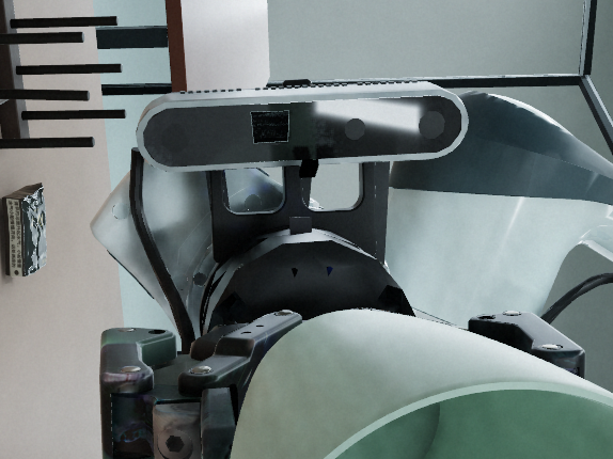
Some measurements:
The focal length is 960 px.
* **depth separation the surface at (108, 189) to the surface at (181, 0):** 529 millimeters
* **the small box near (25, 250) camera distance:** 814 millimeters
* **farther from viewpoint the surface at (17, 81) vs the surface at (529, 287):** The surface at (17, 81)
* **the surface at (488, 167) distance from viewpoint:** 449 millimeters
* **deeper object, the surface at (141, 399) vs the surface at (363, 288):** The surface at (363, 288)
